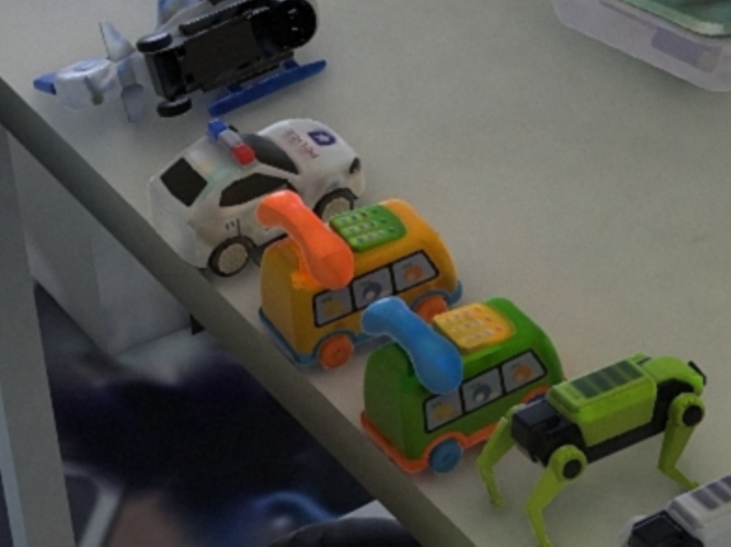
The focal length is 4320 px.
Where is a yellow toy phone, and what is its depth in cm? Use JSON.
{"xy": [387, 255], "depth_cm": 269.8}
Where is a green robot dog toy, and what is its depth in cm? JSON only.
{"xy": [637, 384], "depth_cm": 255.8}
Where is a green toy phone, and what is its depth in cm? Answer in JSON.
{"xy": [434, 404], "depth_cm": 259.9}
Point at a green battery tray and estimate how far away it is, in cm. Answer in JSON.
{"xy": [730, 12], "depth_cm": 287.8}
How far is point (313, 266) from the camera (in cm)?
266.1
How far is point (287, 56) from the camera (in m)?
2.94
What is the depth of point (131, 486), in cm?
374.7
